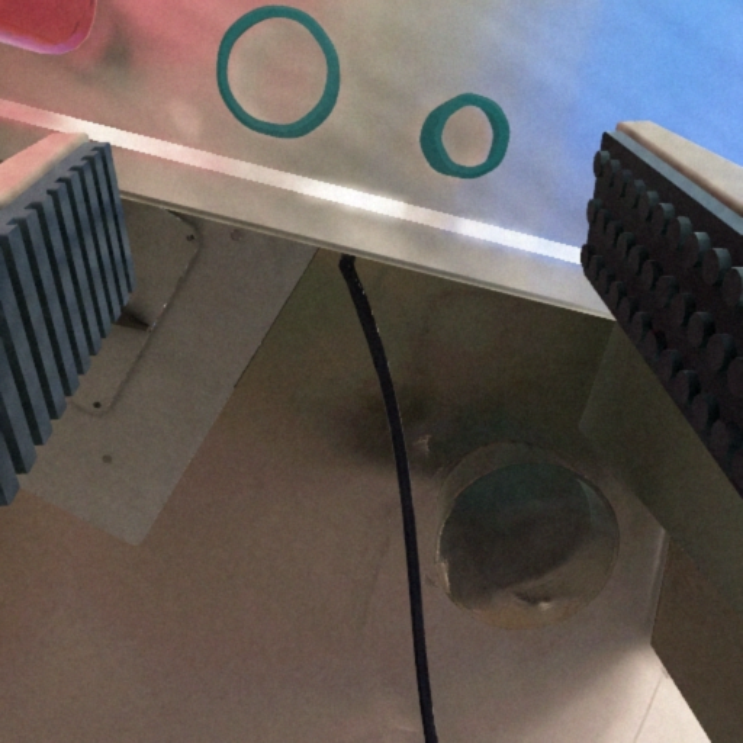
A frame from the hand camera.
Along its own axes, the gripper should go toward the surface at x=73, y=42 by 0.079 m to the left and 0.003 m up.
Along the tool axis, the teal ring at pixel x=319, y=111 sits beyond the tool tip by 0.124 m.
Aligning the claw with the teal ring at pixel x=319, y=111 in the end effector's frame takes 0.009 m to the left and 0.014 m down.
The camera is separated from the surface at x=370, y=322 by 0.329 m.
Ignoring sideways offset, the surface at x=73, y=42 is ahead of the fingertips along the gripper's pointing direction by 0.135 m.
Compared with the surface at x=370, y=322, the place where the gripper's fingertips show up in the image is higher.
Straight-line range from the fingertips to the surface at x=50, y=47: 0.153 m.
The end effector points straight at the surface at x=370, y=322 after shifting 0.008 m to the right and 0.119 m down.
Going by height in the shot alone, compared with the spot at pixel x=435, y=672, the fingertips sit higher.
